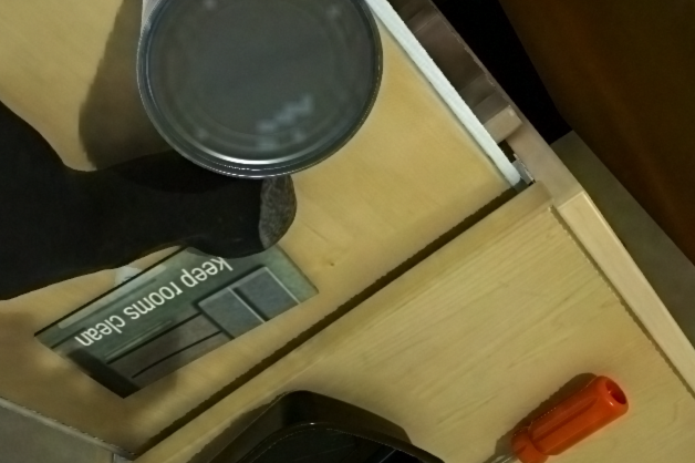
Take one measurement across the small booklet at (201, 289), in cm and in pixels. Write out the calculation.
Physical span ≈ 15.5 cm
Opposite edges: (67, 362), (281, 247)
Span in the image = sqrt((281 - 67)^2 + (362 - 247)^2) = 243 px
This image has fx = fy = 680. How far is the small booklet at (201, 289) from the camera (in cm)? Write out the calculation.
Distance = focal length * physical span / span in the image = 680 * 15.5 / 243 = 43.4 cm
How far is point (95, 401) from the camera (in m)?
0.46
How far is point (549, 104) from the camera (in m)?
1.21
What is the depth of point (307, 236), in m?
0.40
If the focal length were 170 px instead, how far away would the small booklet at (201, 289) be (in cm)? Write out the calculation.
Distance = focal length * physical span / span in the image = 170 * 15.5 / 243 = 10.8 cm
